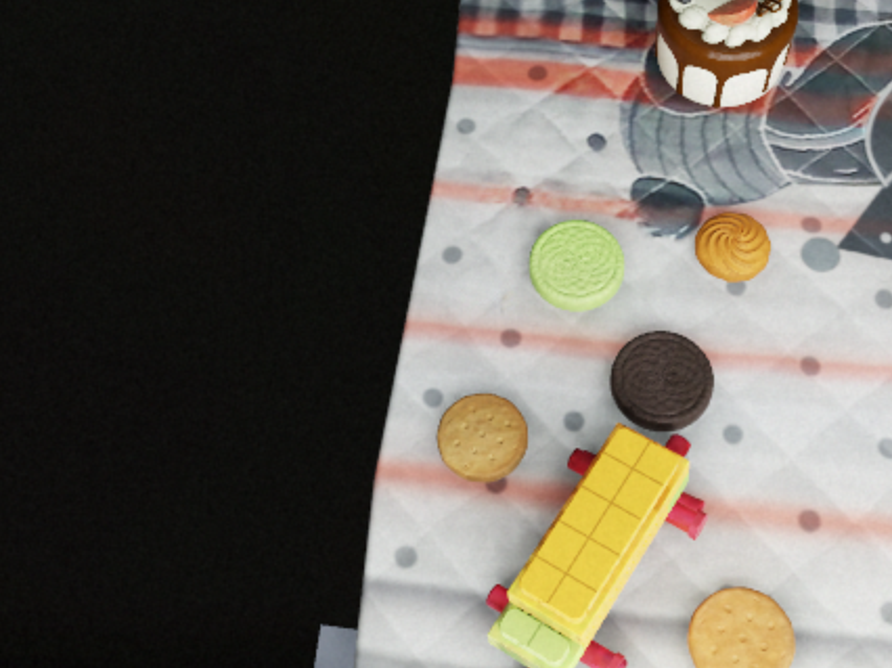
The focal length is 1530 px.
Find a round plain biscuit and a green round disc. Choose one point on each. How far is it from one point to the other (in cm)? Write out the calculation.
Round plain biscuit: at (470, 451), depth ~ 62.2 cm
Green round disc: at (587, 277), depth ~ 65.8 cm
Offset in the image plane ~ 8.4 cm
Depth offset = 65.8 - 62.2 = 3.6 cm
Total distance = sqrt(offset in the image plane**2 + depth offset**2) = sqrt(8.4**2 + 3.6**2) = 9.1 cm
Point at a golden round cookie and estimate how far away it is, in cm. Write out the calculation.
Location: (717, 629)
Edge pixels: (687, 633), (793, 633)
Apparent span = 793 - 687 = 106 px
Actual span ~ 4.0 cm
Distance from the camera = focal length * actual span / apparent span = 1530 * 4.0 / 106 = 57.7 cm
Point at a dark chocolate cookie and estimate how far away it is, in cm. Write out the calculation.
Location: (677, 388)
Edge pixels: (609, 381), (713, 381)
Apparent span = 713 - 609 = 104 px
Actual span ~ 4.3 cm
Distance from the camera = focal length * actual span / apparent span = 1530 * 4.3 / 104 = 63.3 cm
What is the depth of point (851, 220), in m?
0.681
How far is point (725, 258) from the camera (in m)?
0.662
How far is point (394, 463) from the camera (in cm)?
62.7
